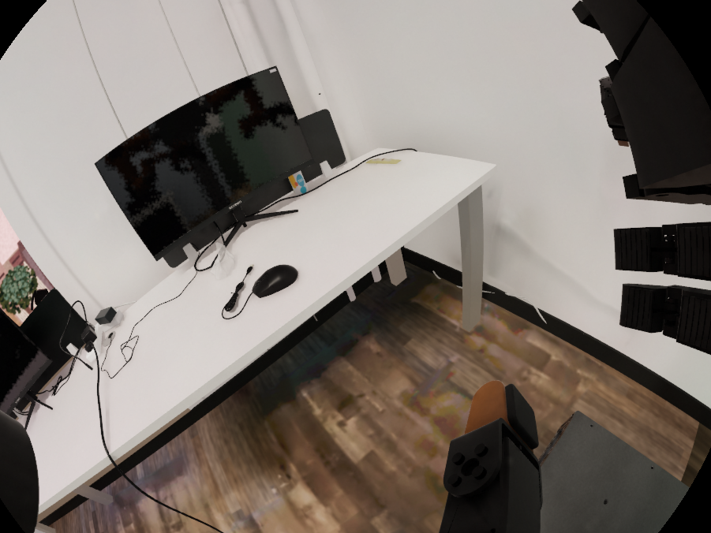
Which object lies further away from the lens, point 176,259 or the translucent plastic bag seen at 225,266?
[a] point 176,259 [b] the translucent plastic bag seen at 225,266
=> [a]
Given 1 metre, is the black monitor seen at 177,186 nearer the camera than that?
[a] No [b] Yes
=> [b]
How far is the black wired mouse seen at 270,277 from me, looking through this camera?
[a] 0.28 metres [b] 0.13 metres [c] 0.58 metres
=> [c]
need distance the black wired mouse seen at 270,277 to the translucent plastic bag seen at 225,266
[a] 0.21 metres [b] 0.06 metres [c] 0.41 metres [d] 0.11 metres
=> [a]
Who's closer to the camera, point 256,282 or point 460,453?
[a] point 256,282 [b] point 460,453
=> [b]
hey which is further back, point 219,132 or point 473,458
[a] point 219,132 [b] point 473,458
=> [a]
How much distance lies between point 240,153 and the black monitor seen at 177,186, point to point?
[a] 0.22 metres [b] 0.06 metres [c] 0.11 metres
=> [a]
